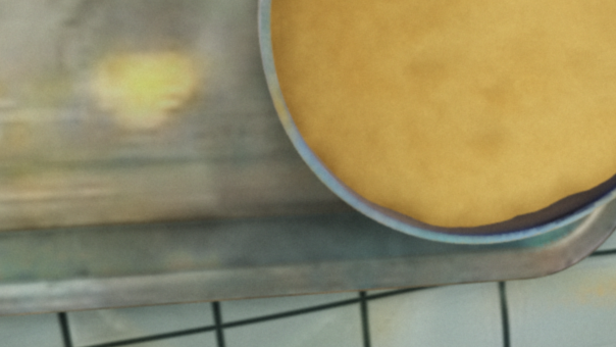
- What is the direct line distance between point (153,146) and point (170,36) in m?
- 0.033 meters.
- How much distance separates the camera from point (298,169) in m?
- 0.311 meters.
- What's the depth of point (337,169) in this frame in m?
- 0.258 meters.
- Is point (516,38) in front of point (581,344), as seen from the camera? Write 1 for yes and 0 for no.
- 1
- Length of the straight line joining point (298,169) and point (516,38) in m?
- 0.079 meters.
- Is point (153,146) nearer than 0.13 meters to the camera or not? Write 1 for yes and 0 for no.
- 0
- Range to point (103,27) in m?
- 0.284 meters.
